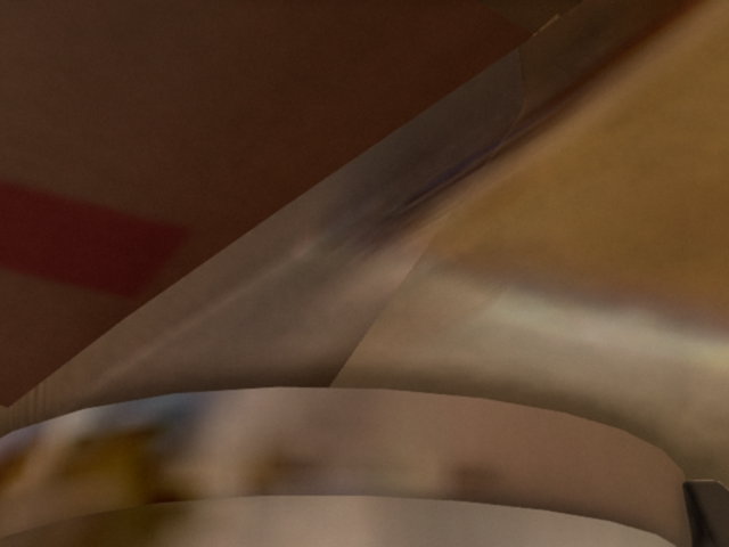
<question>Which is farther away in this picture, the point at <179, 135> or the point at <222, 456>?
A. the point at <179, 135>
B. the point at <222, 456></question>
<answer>A. the point at <179, 135></answer>
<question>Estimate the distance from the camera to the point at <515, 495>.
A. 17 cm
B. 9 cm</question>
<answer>B. 9 cm</answer>
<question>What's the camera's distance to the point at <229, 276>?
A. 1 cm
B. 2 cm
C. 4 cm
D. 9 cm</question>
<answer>D. 9 cm</answer>
